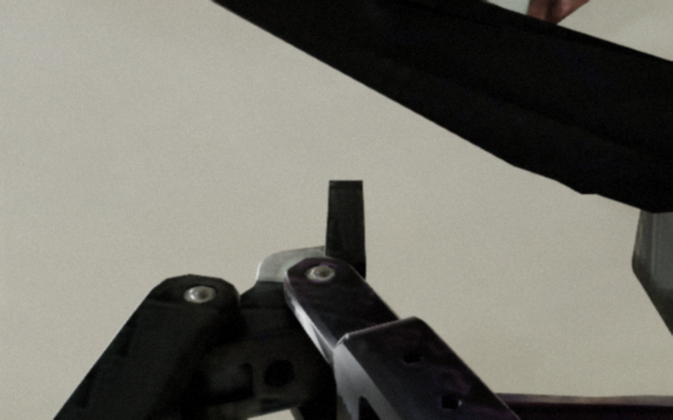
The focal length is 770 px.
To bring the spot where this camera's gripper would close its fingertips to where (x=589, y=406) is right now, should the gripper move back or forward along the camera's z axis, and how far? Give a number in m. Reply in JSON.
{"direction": "back", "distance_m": 0.073}

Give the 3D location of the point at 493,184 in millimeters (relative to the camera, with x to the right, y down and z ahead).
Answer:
(80, -13, 392)

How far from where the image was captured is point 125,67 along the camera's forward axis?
1.062ft

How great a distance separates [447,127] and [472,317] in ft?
1.613

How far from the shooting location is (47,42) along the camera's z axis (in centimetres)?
31.2

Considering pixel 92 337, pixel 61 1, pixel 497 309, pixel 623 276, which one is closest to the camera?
pixel 61 1

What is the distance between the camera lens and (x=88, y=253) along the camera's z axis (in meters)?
0.447

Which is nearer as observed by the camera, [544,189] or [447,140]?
[447,140]

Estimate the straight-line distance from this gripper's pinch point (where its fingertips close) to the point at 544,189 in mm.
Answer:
237

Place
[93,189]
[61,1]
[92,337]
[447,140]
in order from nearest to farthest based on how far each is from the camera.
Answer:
[61,1] < [447,140] < [93,189] < [92,337]

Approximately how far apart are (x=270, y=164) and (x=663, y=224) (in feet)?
0.810

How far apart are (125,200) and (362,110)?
140 millimetres

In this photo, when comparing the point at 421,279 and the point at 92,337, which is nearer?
the point at 421,279

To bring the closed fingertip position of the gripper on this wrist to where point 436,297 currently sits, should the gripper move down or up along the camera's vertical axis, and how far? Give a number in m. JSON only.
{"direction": "down", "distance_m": 0.055}

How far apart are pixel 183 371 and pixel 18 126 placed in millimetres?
288

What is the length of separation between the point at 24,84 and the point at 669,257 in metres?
0.277

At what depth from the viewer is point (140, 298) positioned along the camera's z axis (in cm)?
49.2

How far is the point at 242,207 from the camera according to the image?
0.409 m

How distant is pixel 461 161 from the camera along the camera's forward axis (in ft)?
1.236

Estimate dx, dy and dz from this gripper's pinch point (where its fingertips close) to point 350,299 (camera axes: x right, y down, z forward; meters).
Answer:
(-0.033, 0.013, -0.057)

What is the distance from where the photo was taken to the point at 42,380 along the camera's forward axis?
60.3 cm

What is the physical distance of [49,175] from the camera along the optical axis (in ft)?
1.264

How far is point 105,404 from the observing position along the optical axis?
93 millimetres

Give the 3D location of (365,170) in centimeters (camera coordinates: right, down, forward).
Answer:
(1.4, -2.0, 38.3)

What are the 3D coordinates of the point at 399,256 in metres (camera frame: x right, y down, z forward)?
(0.037, 0.027, 0.451)

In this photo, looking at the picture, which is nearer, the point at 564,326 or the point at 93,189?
the point at 93,189

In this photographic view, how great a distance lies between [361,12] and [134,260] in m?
0.432
